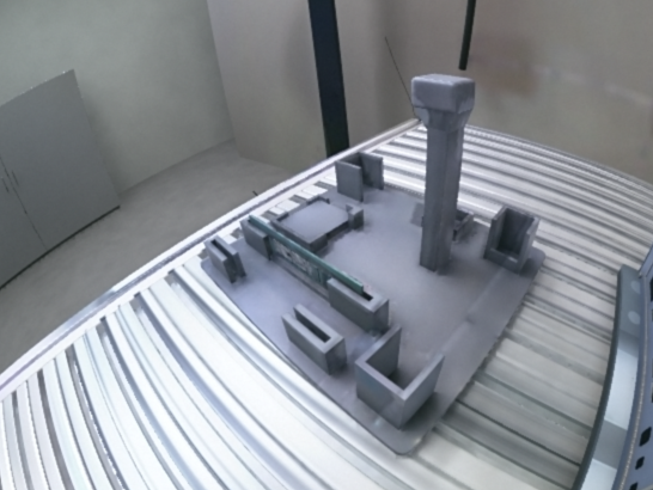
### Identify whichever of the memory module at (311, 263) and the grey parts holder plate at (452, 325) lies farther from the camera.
the memory module

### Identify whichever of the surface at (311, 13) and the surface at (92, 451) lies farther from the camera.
the surface at (311, 13)

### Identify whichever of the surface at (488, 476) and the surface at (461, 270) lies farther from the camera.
the surface at (461, 270)

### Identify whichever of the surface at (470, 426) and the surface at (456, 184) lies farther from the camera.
the surface at (456, 184)

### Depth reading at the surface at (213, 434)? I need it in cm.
15.7 centimeters

